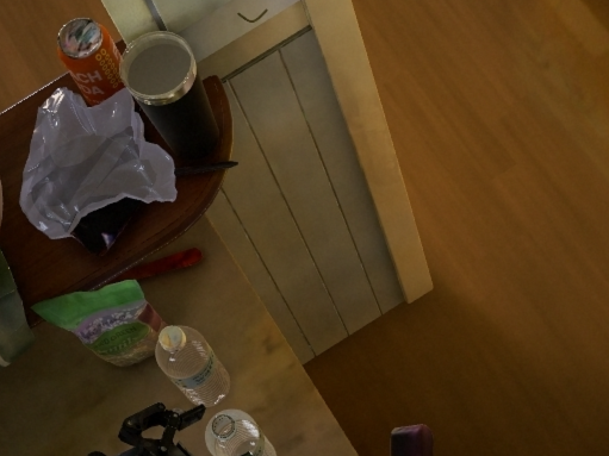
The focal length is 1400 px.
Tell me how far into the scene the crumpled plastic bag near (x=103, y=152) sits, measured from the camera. About 5.5 feet
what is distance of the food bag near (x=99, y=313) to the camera About 5.5 feet
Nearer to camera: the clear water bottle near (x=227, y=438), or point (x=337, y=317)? The clear water bottle near (x=227, y=438)
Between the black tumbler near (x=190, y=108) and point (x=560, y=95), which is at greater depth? Point (x=560, y=95)
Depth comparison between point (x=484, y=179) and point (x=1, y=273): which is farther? Point (x=484, y=179)
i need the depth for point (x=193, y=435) About 5.8 feet
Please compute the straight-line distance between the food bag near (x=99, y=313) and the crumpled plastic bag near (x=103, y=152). About 0.6 feet
